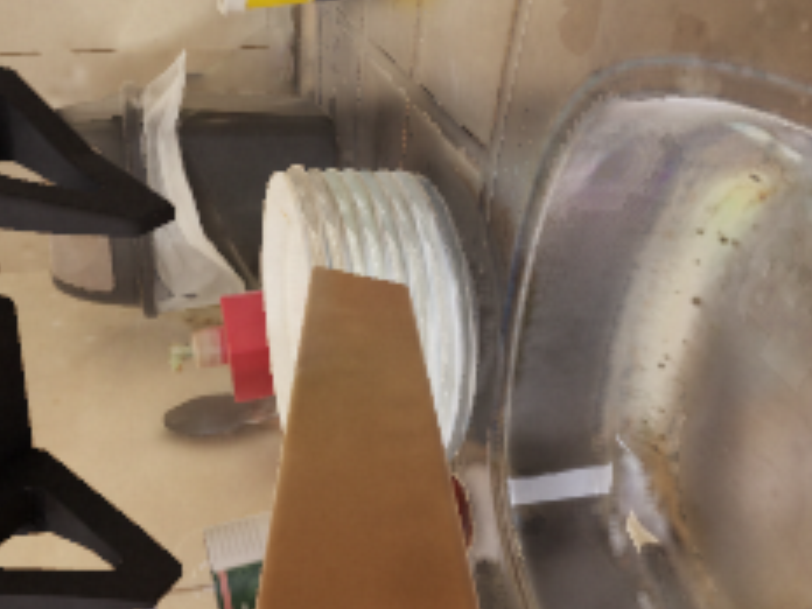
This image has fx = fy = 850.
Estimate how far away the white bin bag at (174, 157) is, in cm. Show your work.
Actual size ~ 23.4 cm
Endpoints: (159, 77), (202, 303)
Apparent size = sqrt((202 - 159)**2 + (303 - 77)**2) = 230 px
Distance = focal length * actual size / apparent size = 850 * 23.4 / 230 = 86.5 cm
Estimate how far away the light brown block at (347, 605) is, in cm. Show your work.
Actual size ~ 1.8 cm
Endpoints: (255, 605), (478, 605)
Apparent size = 478 - 255 = 223 px
Distance = focal length * actual size / apparent size = 850 * 1.8 / 223 = 6.9 cm
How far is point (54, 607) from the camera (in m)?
0.20
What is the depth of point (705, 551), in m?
0.48
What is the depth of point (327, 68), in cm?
88.5
